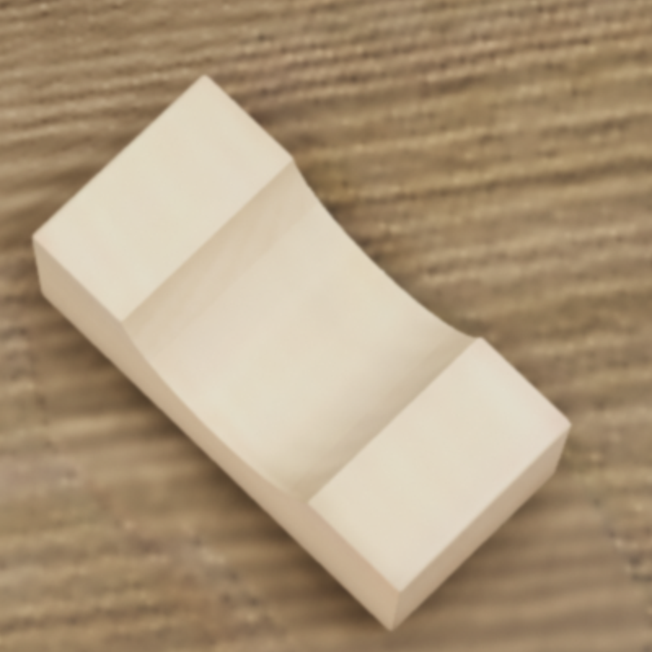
dist the wooden arch block near (295, 336) to pixel (52, 463) - 3.7 cm
distance from camera to the wooden arch block near (295, 336) - 56.4 cm
dist pixel (449, 579) to pixel (110, 618) - 4.2 cm
pixel (361, 62)–pixel (118, 69) distance - 3.0 cm
pixel (52, 463) depth value - 57.8 cm
